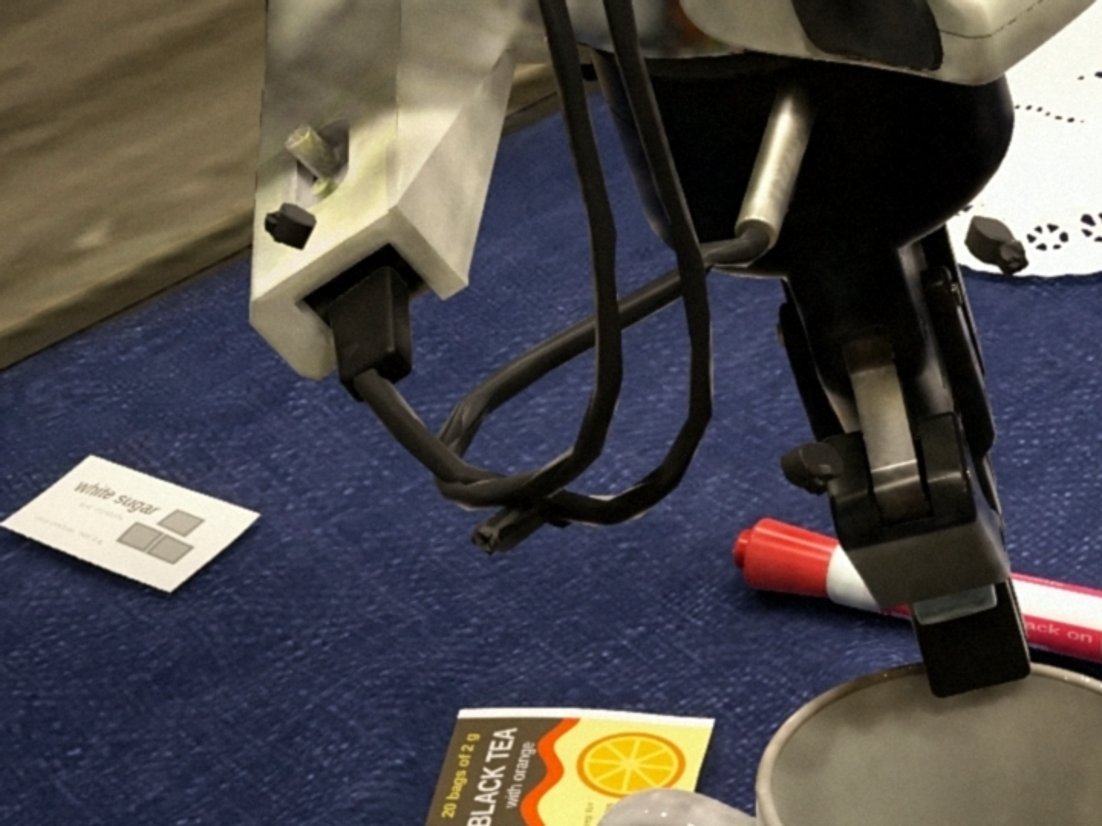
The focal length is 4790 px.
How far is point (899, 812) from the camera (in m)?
1.020
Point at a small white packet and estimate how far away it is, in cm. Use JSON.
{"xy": [114, 508], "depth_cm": 127.2}
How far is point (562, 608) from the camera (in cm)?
123.6
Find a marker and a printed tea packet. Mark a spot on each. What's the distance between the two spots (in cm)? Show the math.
Marker: at (1069, 621), depth ≈ 119.2 cm
Printed tea packet: at (571, 774), depth ≈ 117.0 cm
Offset in the image plane ≈ 12.8 cm
Depth offset = 119.2 - 117.0 = 2.2 cm
Total distance = √(offset in the image plane² + depth offset²) = √(12.8² + 2.2²) = 13.0 cm
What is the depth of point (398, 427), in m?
0.820
